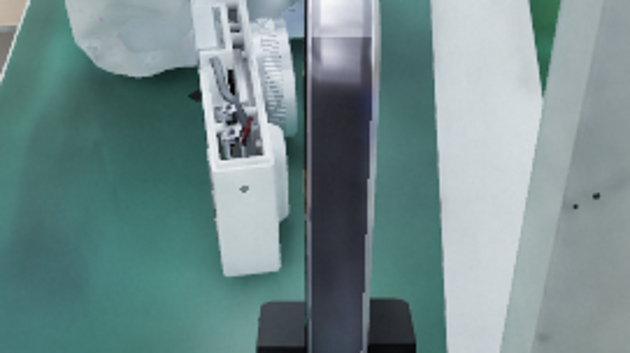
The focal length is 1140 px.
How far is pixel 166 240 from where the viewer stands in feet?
1.51

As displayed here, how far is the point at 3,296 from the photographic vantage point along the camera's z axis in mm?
439

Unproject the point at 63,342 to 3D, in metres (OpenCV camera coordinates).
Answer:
(-0.093, 0.062, 0.422)

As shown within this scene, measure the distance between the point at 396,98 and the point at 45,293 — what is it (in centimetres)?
18.2

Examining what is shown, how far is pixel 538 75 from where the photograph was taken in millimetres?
533

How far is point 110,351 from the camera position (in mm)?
419

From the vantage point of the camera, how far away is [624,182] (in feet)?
0.77

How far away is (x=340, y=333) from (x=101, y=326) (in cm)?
28.8

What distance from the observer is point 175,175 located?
48.7cm

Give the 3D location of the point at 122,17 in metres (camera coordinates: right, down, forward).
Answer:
(-0.085, -0.070, 0.512)

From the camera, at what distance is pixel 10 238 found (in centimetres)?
46.1

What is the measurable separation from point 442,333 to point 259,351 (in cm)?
26.2

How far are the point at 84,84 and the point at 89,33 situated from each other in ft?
0.08

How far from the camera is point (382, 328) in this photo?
176mm
